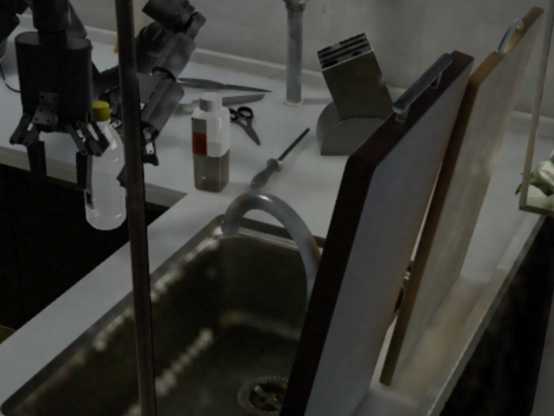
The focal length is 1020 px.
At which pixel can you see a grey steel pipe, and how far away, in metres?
[296,5], 2.131 metres

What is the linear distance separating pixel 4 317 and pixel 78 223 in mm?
377

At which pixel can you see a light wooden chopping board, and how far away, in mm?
(465, 167), 1263 mm

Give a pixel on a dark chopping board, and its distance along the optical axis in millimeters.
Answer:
(359, 281), 999 millimeters

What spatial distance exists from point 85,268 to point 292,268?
0.541 m

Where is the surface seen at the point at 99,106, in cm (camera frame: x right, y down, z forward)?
(-27.5, -15.7, 159.1)

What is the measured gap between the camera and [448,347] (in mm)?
1462

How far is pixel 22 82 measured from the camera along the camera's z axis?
1.346m

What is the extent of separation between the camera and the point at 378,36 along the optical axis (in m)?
2.222

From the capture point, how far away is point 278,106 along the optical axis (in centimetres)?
223.2

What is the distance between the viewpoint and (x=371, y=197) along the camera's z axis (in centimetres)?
89.2

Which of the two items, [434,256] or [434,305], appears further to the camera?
[434,305]

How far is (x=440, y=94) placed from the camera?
39.79 inches

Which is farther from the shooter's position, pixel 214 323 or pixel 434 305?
pixel 214 323

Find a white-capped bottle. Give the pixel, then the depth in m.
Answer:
(206, 166), 1.841 m

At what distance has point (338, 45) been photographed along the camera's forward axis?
200.1 centimetres

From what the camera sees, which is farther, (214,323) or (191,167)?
(191,167)

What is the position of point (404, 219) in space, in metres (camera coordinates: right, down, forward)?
(0.138, 0.013, 1.101)

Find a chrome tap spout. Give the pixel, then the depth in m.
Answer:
(296, 231), 1.220 m

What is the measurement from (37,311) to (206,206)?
61.1 cm

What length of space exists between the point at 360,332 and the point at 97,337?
0.527 metres

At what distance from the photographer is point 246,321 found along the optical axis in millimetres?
1841
